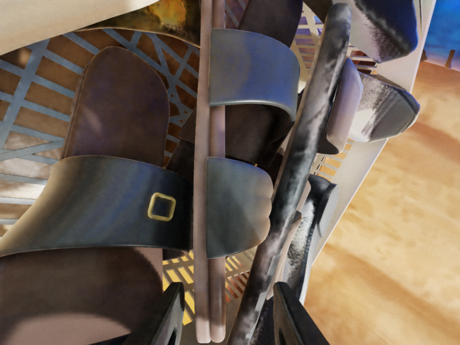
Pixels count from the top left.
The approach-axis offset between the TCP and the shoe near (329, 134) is 0.039 m.
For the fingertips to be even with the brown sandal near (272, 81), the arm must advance 0.032 m.
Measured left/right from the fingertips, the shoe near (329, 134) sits 0.048 m to the right.
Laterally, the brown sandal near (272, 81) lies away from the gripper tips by 0.018 m to the right.
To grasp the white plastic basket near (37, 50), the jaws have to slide left.
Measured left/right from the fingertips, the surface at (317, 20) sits 0.111 m to the right.
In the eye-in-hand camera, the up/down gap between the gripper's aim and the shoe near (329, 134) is 0.059 m up.
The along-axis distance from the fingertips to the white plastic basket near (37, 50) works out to 0.075 m.
